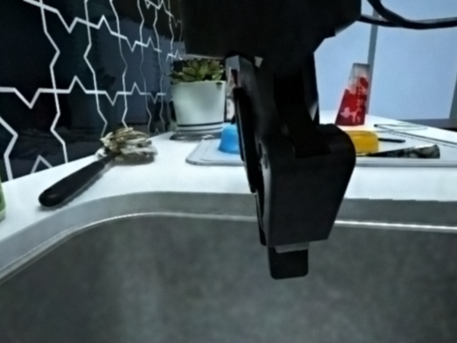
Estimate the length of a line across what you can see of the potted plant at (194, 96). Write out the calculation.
Real span ≈ 11.4 cm
Edge pixels: (171, 96), (225, 96)
Apparent span = 225 - 171 = 54 px
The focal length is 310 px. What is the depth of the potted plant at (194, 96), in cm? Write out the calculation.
Distance = focal length · real span / apparent span = 310 · 11.4 / 54 = 65.4 cm
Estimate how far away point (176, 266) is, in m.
0.317
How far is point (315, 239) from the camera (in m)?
0.138
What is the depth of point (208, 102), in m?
0.651
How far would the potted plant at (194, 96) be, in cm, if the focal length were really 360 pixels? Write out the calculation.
Distance = focal length · real span / apparent span = 360 · 11.4 / 54 = 76.0 cm
